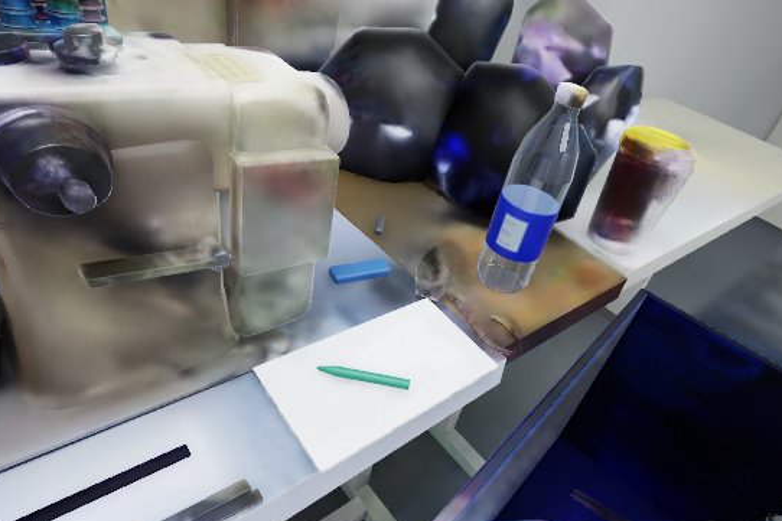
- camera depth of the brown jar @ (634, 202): 68.1 cm
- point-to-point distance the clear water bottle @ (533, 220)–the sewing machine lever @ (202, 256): 32.6 cm
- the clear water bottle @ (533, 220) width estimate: 6.3 cm
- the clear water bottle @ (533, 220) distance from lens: 53.3 cm
